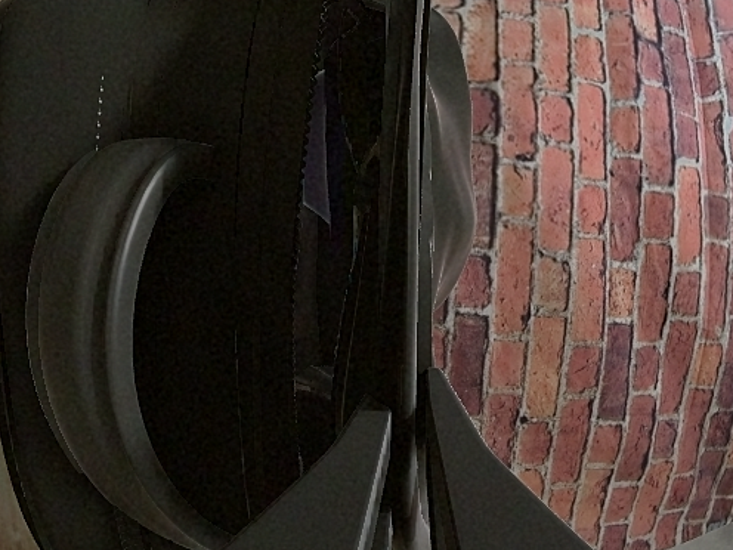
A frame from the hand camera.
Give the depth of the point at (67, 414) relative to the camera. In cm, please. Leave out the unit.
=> 7.6
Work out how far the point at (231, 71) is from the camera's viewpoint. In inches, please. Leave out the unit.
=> 3.7
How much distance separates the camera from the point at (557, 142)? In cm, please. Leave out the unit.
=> 72.5
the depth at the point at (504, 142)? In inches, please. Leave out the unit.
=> 29.0
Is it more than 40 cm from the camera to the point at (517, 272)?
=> Yes
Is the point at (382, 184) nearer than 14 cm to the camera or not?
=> Yes
